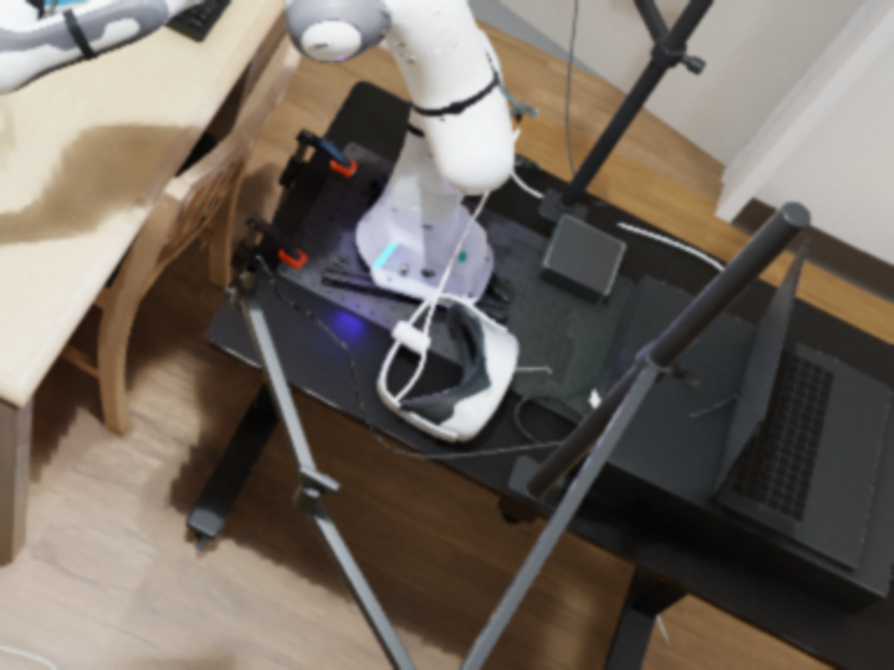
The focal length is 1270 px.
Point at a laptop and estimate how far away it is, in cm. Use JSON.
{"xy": [820, 487], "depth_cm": 188.2}
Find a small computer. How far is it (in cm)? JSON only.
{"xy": [587, 257], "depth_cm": 207.5}
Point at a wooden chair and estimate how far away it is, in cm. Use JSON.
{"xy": [217, 196], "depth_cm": 218.8}
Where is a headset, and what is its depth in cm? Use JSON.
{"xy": [476, 338], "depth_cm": 189.3}
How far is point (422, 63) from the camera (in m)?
1.57
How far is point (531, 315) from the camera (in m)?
2.04
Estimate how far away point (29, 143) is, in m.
1.97
